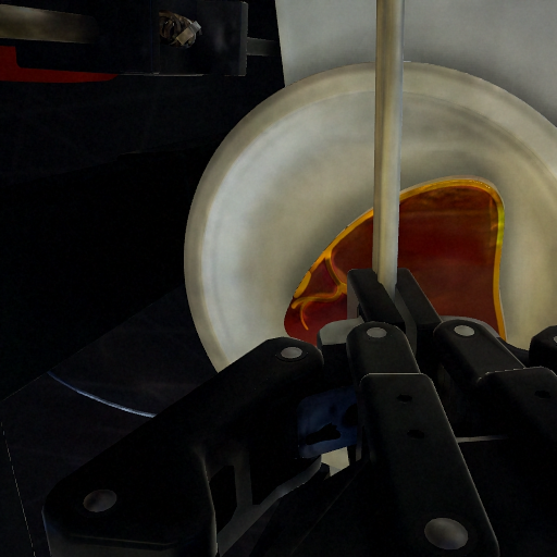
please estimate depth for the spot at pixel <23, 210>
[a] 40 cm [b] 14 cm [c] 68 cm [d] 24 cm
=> d
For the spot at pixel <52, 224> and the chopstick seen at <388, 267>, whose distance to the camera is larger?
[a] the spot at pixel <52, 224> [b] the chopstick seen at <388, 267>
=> a
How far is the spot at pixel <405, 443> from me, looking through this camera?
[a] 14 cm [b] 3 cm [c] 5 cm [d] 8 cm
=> d
